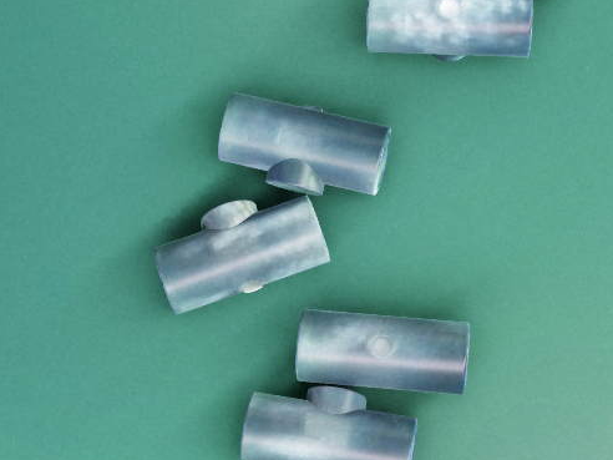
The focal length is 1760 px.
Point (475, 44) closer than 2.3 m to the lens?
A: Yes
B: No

A

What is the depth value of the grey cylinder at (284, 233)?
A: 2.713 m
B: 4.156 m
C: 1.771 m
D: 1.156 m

D

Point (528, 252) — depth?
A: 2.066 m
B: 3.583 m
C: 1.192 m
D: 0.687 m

C

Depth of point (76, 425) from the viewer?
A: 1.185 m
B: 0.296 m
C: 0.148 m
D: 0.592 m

A

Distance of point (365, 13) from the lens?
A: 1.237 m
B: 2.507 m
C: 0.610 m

A

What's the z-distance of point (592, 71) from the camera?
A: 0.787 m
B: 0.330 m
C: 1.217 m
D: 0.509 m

C

